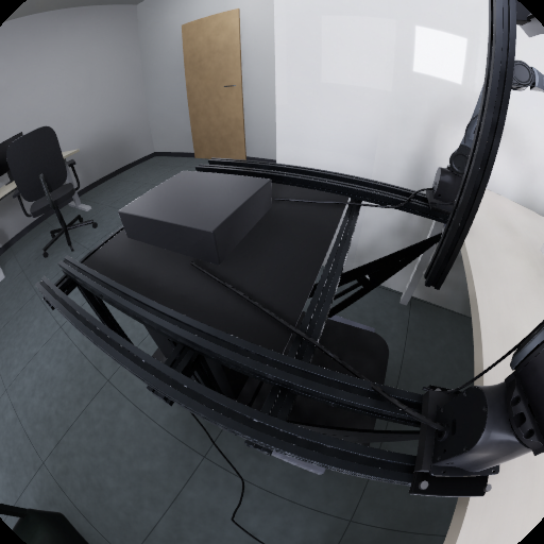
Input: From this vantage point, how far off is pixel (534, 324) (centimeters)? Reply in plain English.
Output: The camera is separated from pixel (534, 324) by 28.7cm.
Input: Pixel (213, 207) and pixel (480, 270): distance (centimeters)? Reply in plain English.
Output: The direct distance between pixel (213, 207) and pixel (480, 270) works out to 55.5cm.
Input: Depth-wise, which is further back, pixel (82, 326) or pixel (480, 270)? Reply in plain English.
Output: Comparing how far pixel (82, 326) and pixel (480, 270) are from the camera, the farther is pixel (480, 270).
